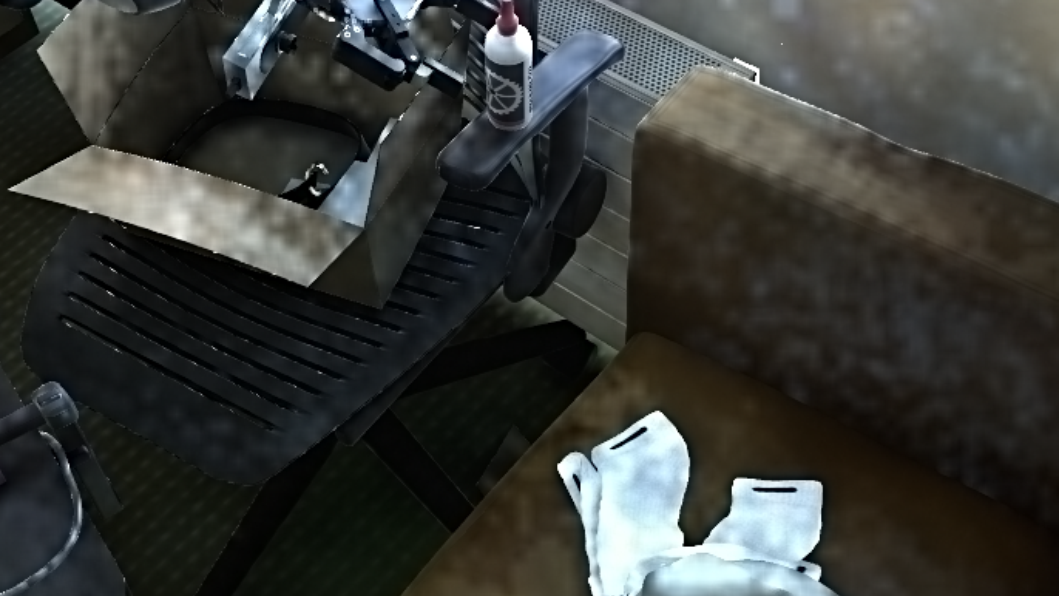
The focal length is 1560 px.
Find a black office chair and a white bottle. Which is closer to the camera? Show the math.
Black office chair: at (510, 192), depth ≈ 164.5 cm
White bottle: at (500, 93), depth ≈ 129.5 cm
Comparison: 129.5 < 164.5
Answer: white bottle
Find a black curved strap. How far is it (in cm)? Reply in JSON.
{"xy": [272, 108], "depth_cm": 172.1}
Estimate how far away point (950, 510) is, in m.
1.372
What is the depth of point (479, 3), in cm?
130.7
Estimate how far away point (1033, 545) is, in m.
1.347
